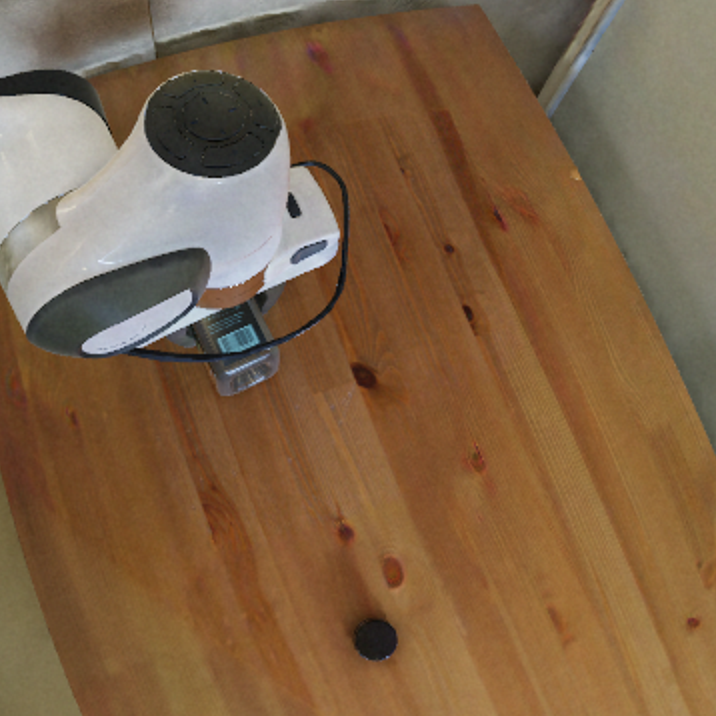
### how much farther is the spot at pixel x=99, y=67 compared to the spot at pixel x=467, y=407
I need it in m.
0.104

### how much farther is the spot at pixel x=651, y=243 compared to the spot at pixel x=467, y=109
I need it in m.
0.293

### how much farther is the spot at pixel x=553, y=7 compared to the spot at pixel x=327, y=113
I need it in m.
0.270

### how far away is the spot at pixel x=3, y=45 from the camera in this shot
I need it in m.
0.664

